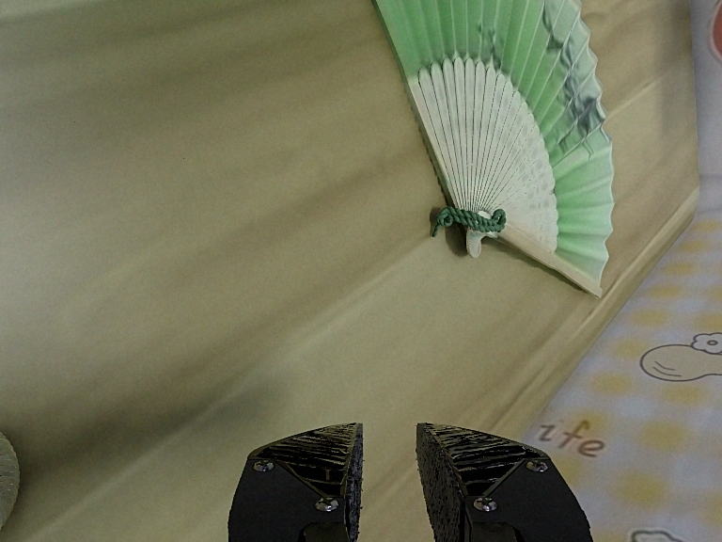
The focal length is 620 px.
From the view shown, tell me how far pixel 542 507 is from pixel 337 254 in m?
0.158

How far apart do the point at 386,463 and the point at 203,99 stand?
7.43 inches

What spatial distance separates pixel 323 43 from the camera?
0.252 m

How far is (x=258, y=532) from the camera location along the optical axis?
0.383 ft

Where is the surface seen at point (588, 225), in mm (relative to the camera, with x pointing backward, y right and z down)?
(-424, 156, -31)

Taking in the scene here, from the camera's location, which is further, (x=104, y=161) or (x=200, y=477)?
(x=200, y=477)

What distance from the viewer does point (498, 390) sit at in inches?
14.65

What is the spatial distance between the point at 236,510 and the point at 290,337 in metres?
0.127

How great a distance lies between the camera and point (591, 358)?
46.7 cm

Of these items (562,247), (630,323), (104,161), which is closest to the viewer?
(104,161)

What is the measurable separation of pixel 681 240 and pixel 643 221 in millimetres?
108

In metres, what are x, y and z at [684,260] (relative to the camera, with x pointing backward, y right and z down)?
(-0.567, 0.299, -0.010)

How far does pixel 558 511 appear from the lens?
125mm

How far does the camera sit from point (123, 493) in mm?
203

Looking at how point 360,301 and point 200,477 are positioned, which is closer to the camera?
point 200,477

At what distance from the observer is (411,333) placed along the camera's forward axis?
12.08 inches

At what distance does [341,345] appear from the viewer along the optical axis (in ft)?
0.892
